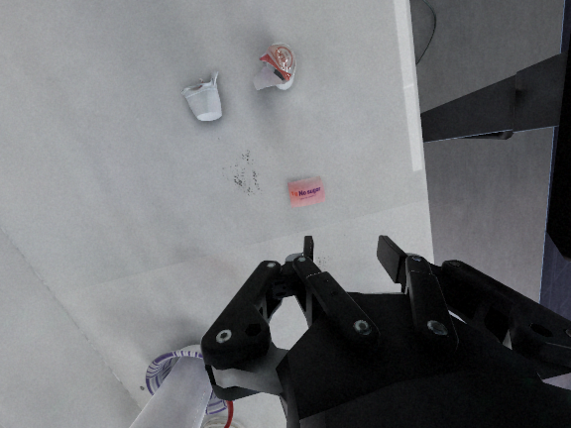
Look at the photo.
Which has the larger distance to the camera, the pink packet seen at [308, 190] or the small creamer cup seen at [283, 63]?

Between the pink packet seen at [308, 190] and the small creamer cup seen at [283, 63], the more distant from the lens is the pink packet.

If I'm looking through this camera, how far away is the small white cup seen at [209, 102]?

The camera sees the small white cup seen at [209, 102] at a depth of 20.9 centimetres.

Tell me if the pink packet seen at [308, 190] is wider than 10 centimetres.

No

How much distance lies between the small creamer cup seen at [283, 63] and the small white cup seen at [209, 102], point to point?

The actual distance between the small creamer cup seen at [283, 63] and the small white cup seen at [209, 102] is close to 8.8 centimetres.

